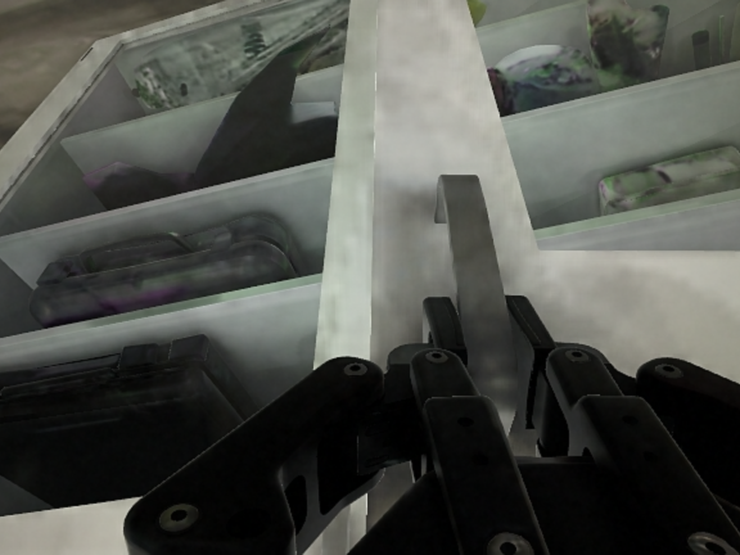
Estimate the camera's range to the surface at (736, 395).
11.0 cm

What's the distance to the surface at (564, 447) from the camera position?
12.7 cm

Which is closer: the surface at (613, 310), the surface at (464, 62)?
The surface at (613, 310)

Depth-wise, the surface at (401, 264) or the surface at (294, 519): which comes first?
The surface at (294, 519)

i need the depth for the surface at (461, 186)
19.5 cm

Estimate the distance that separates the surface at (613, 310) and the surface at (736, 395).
7.9 cm

